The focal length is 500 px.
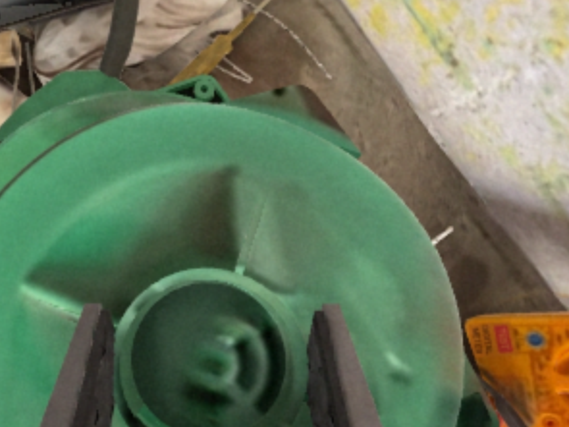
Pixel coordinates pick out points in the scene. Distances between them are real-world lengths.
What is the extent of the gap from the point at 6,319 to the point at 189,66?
0.764 ft

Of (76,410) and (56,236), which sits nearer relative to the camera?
(76,410)

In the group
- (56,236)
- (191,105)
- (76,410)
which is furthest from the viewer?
(191,105)

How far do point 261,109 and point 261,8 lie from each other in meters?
0.217

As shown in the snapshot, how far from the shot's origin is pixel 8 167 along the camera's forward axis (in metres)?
0.200

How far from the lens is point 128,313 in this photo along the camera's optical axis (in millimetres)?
118

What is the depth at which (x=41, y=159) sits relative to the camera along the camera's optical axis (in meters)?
0.142

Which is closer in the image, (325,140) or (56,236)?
(56,236)

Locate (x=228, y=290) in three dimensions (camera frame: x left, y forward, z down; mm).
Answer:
(16, 141, 22)

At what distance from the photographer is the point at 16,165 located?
202 mm

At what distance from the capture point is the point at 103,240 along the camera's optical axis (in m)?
0.133

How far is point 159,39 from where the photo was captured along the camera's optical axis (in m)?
0.316

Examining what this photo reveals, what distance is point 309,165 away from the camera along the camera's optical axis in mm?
148

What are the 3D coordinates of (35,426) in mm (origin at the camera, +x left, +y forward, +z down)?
(66, 122, 56)

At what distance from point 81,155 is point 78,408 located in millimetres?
76

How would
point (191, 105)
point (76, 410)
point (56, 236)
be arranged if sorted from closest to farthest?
point (76, 410) → point (56, 236) → point (191, 105)

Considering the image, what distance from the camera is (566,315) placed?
29.5 centimetres

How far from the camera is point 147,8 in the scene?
0.306 metres

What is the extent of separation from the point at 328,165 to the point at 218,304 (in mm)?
52

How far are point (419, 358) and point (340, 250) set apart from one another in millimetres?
37

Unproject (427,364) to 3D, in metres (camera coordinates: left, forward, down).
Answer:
(-0.039, 0.145, 0.042)

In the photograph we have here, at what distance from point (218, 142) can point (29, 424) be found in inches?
3.68
